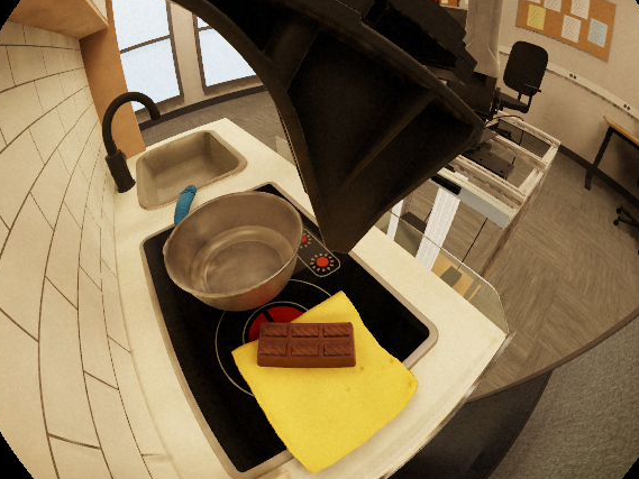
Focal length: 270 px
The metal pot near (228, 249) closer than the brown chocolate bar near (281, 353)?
Nope.
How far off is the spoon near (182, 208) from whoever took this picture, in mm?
287 mm.
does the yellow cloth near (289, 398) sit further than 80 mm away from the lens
Yep.
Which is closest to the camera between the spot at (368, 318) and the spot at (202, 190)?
The spot at (368, 318).
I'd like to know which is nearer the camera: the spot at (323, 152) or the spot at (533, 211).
The spot at (323, 152).
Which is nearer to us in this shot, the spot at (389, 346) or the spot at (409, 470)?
The spot at (389, 346).
